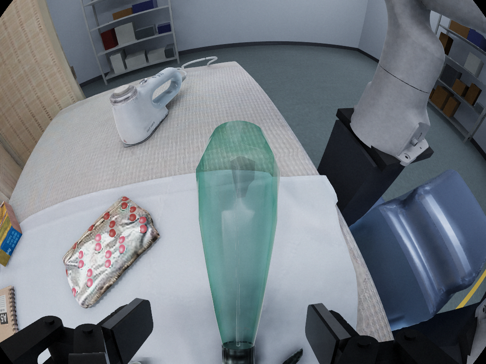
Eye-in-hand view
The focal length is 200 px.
For the translucent green container @ [245, 157], the width is 2.7 in.
Of the translucent green container @ [245, 157] and the white garment steamer @ [146, 115], the one in front from the camera's view is the translucent green container.
